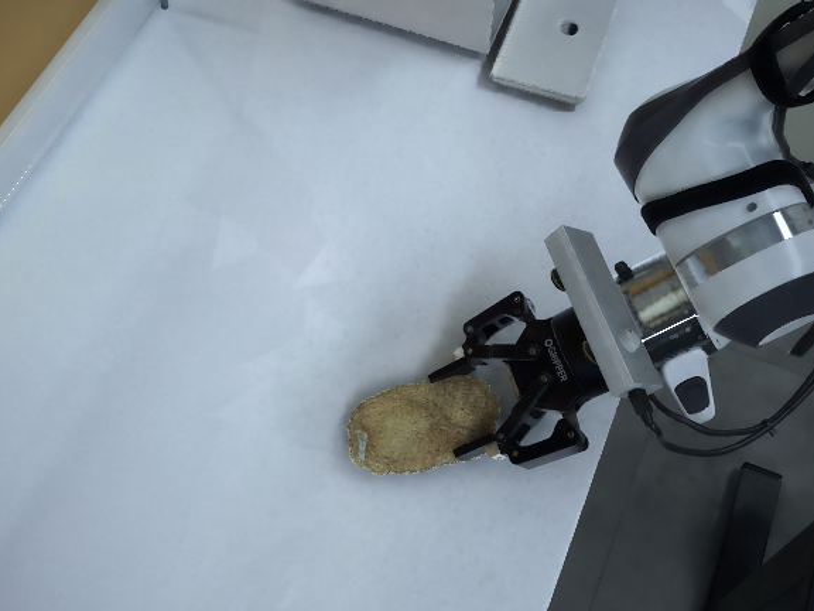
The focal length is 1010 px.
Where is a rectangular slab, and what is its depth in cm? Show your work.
Position in the image: (565, 64)
Opposite edges: (507, 25), (599, 56)
Span in pixels = sqrt((599 - 507)^2 + (56 - 25)^2) = 97 px
True span ≈ 10.1 cm
Depth = focal length * true span / span in pixels = 1010 * 10.1 / 97 = 105.2 cm
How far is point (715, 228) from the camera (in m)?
0.64
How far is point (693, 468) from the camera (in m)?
1.74
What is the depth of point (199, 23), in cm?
107.9
